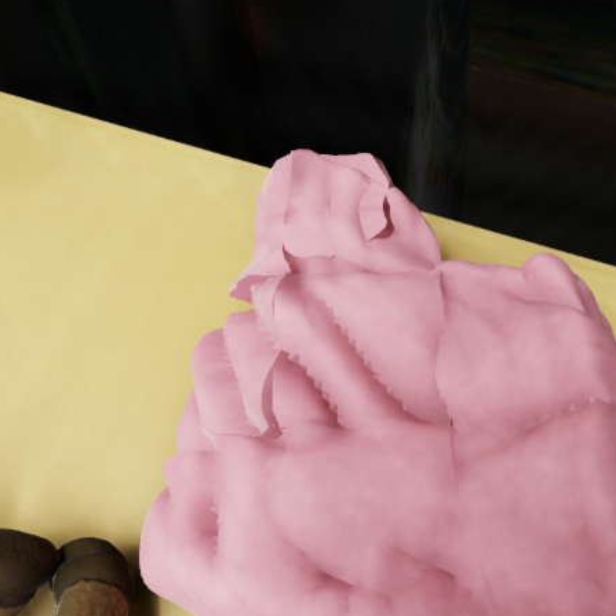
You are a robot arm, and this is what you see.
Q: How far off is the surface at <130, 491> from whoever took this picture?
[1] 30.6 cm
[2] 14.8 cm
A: [1]
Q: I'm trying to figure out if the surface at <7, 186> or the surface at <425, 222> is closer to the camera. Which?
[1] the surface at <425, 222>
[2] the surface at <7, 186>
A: [1]
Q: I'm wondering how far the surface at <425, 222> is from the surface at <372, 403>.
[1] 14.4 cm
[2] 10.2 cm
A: [2]
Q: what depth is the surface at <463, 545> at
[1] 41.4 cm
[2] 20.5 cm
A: [2]
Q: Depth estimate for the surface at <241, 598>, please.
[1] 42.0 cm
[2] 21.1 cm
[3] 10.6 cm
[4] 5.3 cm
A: [2]
